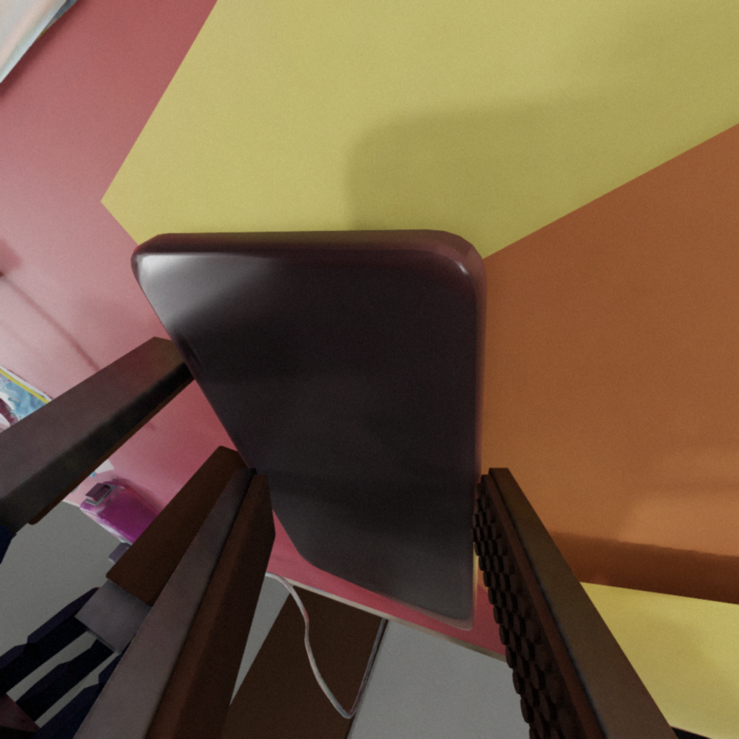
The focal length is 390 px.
Is the phone located at [281, 340] farther from the camera than the white cable located at [353, 709], or is it the other way around? Answer: The white cable.
Which has the lower depth value, pixel [159, 273] or pixel [180, 166]? Answer: Pixel [159, 273].
What's the z-distance of pixel [460, 450] from the camera? Report lengths in mm. Answer: 85 mm.
